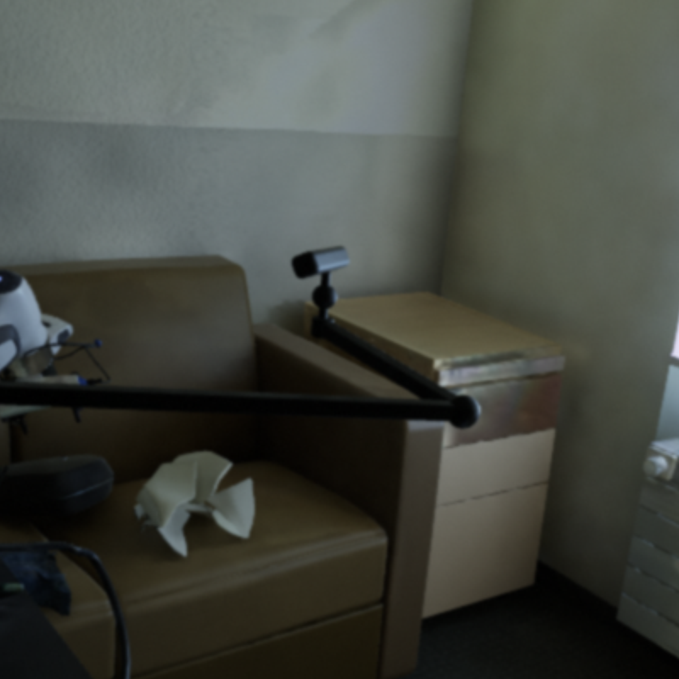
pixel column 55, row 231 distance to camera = 2.38 meters.
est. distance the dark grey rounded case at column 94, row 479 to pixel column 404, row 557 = 0.65 meters.
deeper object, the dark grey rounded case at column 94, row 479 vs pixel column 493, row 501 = Pixel column 493, row 501.
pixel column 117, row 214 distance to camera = 2.45 meters.
